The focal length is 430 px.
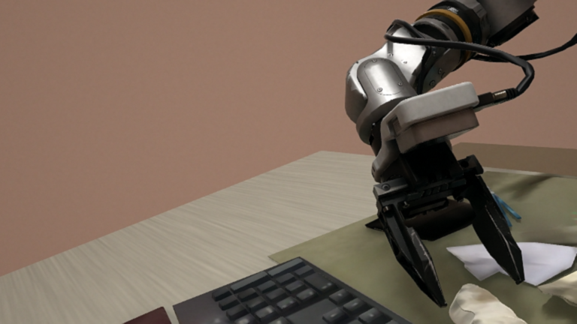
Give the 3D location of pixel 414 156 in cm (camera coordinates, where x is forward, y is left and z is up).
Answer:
(30.7, -8.9, 0.4)

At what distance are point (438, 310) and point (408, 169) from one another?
11.5 centimetres

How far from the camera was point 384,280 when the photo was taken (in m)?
0.386

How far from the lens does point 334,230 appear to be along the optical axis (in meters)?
0.513

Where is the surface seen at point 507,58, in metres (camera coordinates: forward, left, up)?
(0.294, -0.148, 0.070)

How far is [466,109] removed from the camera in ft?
0.866

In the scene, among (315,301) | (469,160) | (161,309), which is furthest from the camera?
(161,309)

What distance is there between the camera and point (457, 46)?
31.4 centimetres

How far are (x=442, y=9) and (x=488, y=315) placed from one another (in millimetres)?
277

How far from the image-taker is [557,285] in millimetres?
305

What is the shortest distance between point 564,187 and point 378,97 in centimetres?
27.8

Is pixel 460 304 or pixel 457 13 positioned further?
pixel 457 13

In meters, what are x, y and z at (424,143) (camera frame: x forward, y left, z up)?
(0.271, -0.085, 0.012)

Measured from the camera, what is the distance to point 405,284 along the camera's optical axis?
0.372 meters

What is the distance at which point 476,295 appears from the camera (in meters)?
0.293

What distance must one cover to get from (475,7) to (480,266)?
0.239 metres

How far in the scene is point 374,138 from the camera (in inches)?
13.58

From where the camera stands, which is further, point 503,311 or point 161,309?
point 161,309

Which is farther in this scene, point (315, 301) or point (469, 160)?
point (315, 301)

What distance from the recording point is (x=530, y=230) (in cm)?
40.6

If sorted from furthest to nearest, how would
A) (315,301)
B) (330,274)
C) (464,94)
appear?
(330,274)
(315,301)
(464,94)

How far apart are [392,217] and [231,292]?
17.2 centimetres

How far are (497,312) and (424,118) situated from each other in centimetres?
13.2
